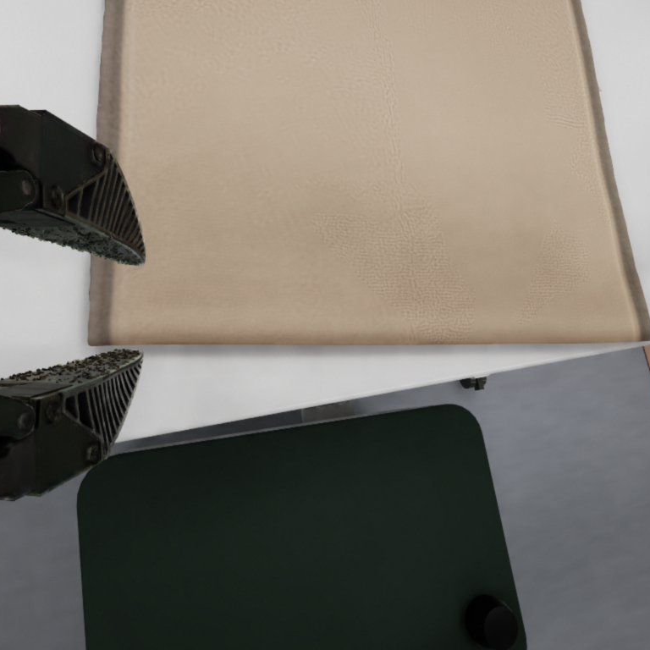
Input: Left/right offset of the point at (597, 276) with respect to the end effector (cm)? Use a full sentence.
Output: The left-right offset of the point at (597, 276) with respect to the end effector is 24.2 centimetres to the right.
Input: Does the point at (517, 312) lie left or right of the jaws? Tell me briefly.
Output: The point at (517, 312) lies to the gripper's right.
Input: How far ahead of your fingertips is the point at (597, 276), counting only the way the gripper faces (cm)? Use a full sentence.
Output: To be level with the point at (597, 276), the gripper must still advance 15.3 centimetres.
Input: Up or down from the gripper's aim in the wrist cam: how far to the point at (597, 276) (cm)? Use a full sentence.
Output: In the wrist camera image, the vertical offset of the point at (597, 276) from the gripper's pointing line is 2.1 centimetres up.
